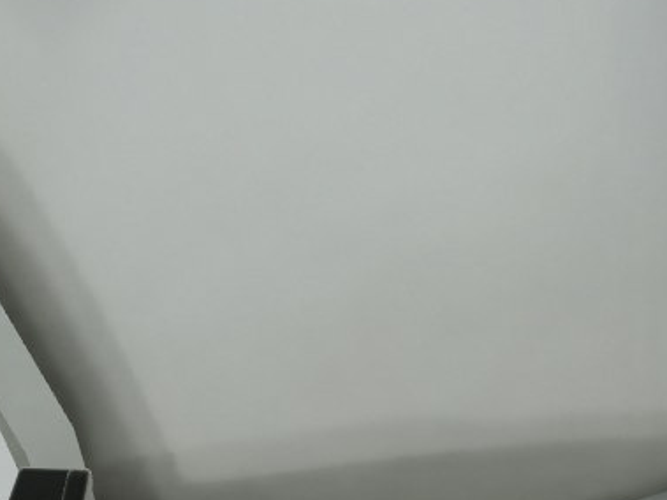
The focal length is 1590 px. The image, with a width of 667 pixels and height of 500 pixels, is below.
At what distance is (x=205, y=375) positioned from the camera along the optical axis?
58.9 cm

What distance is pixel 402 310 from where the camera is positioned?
53.8 cm

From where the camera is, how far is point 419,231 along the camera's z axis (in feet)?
1.72

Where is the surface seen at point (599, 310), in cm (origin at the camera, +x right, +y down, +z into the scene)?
(8.2, 1.9, 50.0)

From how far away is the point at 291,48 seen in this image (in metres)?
0.53

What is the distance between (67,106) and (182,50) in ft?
0.19

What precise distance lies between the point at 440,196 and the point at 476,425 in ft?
0.26

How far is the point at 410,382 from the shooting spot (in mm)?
546

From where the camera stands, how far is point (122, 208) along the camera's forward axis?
23.02 inches

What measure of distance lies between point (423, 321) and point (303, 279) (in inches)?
1.84

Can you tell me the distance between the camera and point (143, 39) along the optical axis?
1.825 feet

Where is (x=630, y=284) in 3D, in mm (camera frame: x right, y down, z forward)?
(90, 10, 491)

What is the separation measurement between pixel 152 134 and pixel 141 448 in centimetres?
12.7

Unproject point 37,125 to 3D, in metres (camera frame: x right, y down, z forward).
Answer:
(-0.111, -0.046, 0.592)

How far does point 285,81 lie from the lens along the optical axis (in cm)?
53.4

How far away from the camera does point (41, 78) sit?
58.4 cm

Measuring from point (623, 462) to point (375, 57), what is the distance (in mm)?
150
